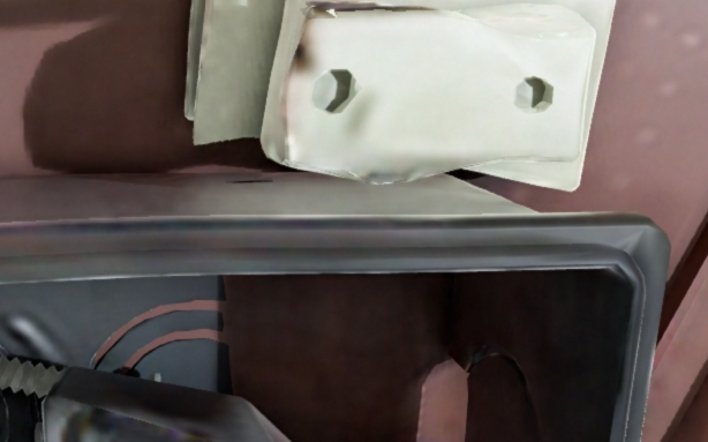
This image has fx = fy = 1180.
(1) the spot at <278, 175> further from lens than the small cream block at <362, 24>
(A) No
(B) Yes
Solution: B
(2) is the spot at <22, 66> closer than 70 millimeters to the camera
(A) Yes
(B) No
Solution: B
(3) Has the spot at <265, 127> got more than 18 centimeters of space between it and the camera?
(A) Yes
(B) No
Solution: B
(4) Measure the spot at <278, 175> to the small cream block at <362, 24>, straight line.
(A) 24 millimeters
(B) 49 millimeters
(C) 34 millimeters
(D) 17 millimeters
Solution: C
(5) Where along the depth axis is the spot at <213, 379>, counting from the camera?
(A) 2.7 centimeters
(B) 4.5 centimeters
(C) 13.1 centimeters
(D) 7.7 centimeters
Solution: C
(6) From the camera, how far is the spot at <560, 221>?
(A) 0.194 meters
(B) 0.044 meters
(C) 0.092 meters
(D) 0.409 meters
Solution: C
